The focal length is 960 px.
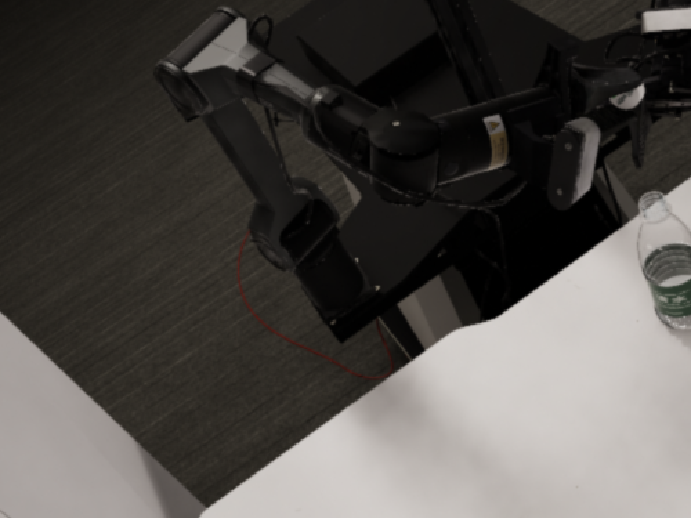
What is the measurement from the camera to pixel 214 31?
0.929 m

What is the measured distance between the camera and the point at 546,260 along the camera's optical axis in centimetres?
160.6

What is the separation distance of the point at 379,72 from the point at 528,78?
0.232 metres

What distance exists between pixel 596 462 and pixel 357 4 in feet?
3.190

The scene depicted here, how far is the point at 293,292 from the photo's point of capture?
99.97 inches

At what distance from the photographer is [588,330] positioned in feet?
3.583

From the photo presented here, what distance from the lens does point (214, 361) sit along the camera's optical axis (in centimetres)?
248.8

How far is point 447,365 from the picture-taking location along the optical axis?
3.771ft

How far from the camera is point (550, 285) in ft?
3.819

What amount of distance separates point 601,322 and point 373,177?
1.410 feet

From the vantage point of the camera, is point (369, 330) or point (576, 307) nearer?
point (576, 307)

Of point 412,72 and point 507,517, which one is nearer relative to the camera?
point 507,517

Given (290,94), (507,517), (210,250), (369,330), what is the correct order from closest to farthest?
(290,94) < (507,517) < (369,330) < (210,250)

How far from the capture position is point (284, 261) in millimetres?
1143

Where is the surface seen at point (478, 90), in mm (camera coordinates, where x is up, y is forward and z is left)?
(220, 1252, -174)

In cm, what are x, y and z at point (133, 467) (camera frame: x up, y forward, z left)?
(-26.1, 120.9, 26.5)

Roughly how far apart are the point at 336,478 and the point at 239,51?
50.0cm
